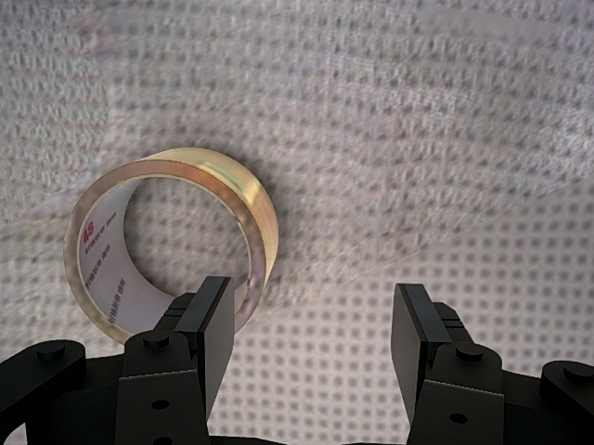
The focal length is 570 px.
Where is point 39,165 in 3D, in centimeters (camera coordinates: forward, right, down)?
(28.6, -12.9, -2.8)

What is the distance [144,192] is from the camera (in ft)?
0.940

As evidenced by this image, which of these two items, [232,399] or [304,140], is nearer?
[304,140]

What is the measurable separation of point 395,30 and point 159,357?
0.670 feet

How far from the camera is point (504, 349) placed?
299 millimetres

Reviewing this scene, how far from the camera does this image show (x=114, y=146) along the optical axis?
0.281m

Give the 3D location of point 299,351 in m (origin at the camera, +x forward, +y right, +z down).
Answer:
(0.305, 0.001, 0.069)

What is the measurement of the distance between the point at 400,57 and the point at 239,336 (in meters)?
0.163

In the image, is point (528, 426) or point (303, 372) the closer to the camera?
point (528, 426)

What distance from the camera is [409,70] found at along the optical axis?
26.5cm

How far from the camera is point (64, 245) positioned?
0.241 meters

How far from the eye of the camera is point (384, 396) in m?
0.309

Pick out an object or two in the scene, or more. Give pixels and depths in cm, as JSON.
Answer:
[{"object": "yellow tape roll", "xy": [90, 220], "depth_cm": 24.3}]

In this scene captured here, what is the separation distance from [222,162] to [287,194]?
0.040 meters

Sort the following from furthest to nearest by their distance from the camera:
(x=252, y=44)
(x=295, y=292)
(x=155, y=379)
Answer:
(x=295, y=292), (x=252, y=44), (x=155, y=379)

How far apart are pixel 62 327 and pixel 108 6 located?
0.548 feet

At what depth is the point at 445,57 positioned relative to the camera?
26.3 centimetres

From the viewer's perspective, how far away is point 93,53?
0.270 m
